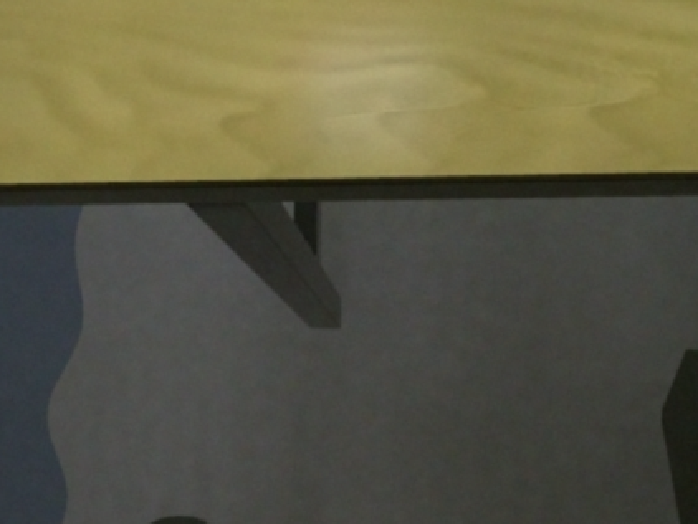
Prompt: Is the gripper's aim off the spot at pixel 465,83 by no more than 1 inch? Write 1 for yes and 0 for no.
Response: 0

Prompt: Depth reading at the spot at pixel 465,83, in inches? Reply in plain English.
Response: 11 inches.

